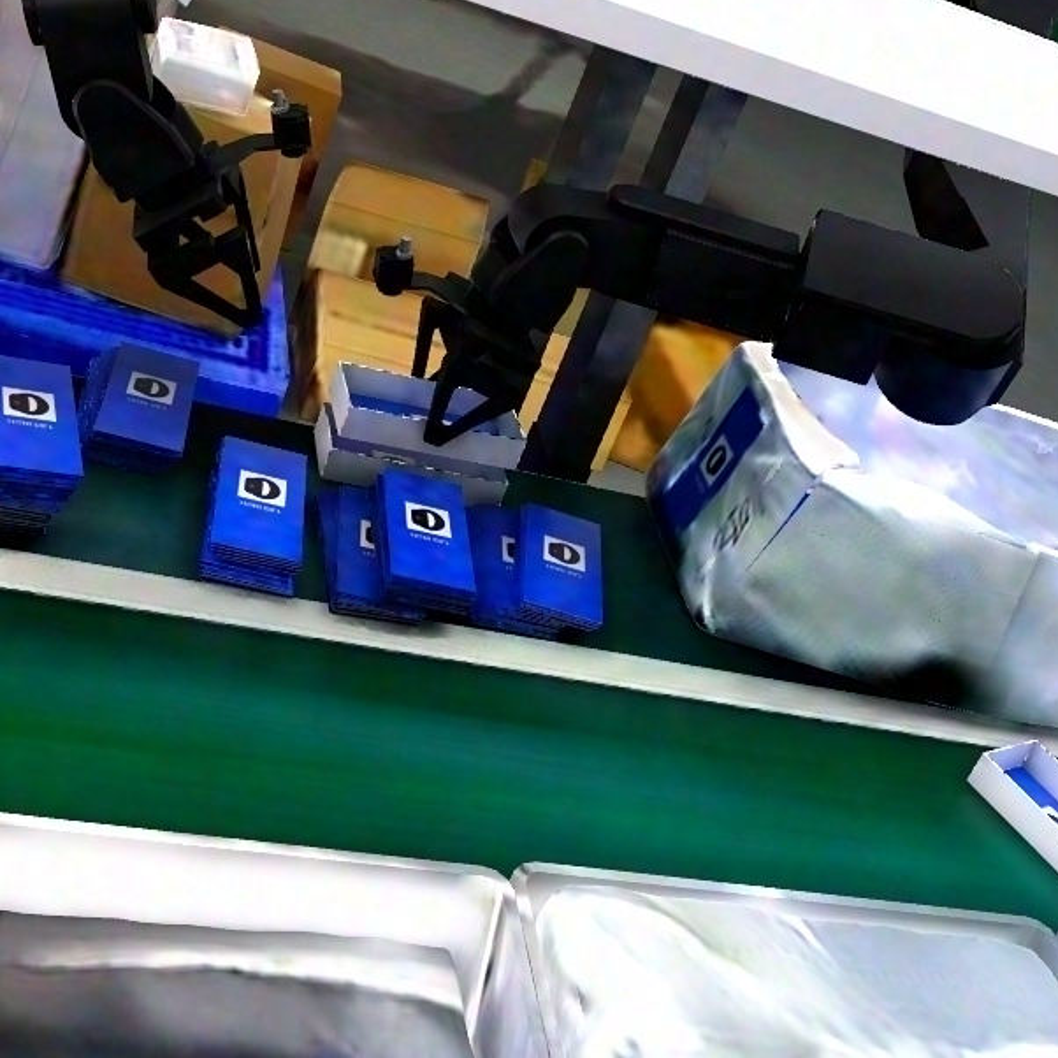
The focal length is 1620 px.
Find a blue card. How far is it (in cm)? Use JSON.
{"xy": [127, 410], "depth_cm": 115.6}
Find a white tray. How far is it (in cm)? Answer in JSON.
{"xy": [507, 457], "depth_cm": 126.6}
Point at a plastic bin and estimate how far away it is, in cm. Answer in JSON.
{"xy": [285, 898], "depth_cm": 80.2}
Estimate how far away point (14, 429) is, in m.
1.04
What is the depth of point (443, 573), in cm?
111.4
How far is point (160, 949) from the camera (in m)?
0.77
